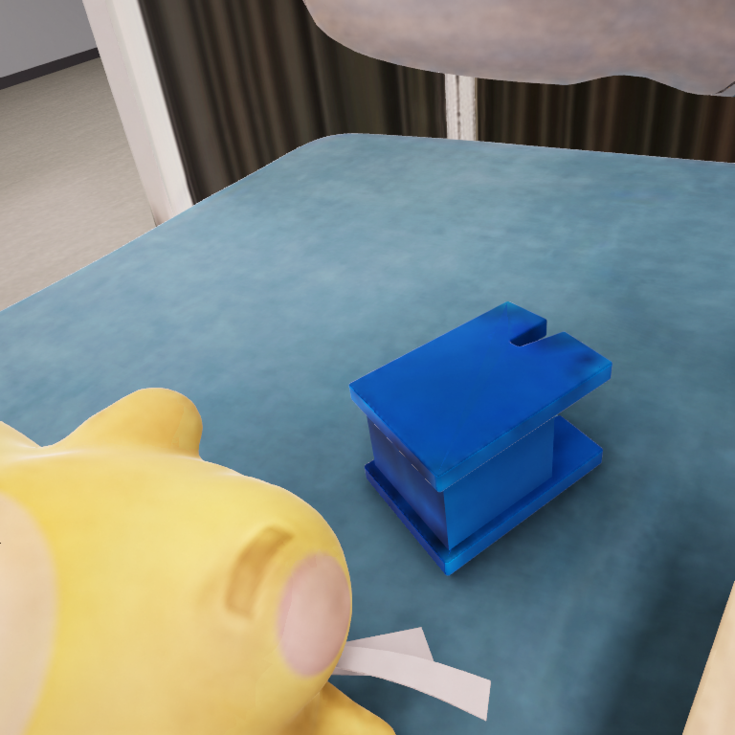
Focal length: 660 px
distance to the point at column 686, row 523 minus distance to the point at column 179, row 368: -134 millimeters
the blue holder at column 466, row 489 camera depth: 241 millimeters
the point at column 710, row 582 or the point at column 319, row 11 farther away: the point at column 710, row 582
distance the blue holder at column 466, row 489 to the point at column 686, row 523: 92 millimeters
